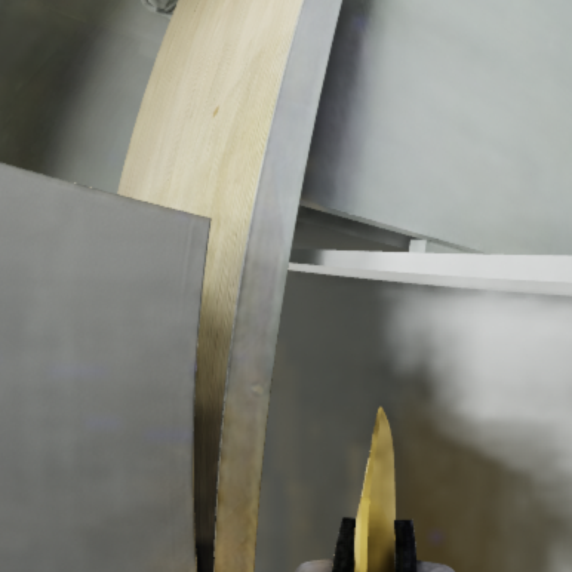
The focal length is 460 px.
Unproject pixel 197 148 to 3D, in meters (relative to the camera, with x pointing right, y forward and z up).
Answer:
(-0.077, 0.372, 0.112)

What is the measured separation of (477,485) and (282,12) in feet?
1.115

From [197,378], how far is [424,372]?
0.506 feet

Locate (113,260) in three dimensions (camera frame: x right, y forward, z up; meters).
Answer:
(-0.061, 0.153, 0.007)

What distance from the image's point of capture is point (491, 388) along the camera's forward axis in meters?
0.259

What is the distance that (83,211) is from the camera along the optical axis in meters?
0.148

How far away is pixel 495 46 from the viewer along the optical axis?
14.88 inches

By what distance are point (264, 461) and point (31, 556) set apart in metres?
0.385

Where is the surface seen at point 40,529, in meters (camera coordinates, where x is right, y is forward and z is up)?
(-0.087, 0.129, -0.084)

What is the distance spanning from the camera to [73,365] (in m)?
0.143

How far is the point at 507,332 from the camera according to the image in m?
0.253

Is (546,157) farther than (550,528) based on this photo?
Yes

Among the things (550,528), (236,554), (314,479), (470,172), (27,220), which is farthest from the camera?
(314,479)

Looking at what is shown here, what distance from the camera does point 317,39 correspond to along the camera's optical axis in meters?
0.257

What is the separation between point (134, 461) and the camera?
150 millimetres

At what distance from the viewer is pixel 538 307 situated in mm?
236

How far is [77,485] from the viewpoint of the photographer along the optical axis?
0.454 ft

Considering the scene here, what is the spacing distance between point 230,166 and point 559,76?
1.435 ft

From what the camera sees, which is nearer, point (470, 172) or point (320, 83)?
point (320, 83)

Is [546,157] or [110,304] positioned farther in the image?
[546,157]

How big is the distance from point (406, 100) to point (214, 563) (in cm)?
35.5

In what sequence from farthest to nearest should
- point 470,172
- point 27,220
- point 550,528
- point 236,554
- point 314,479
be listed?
point 314,479 → point 470,172 → point 236,554 → point 550,528 → point 27,220

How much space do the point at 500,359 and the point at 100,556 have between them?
0.236m
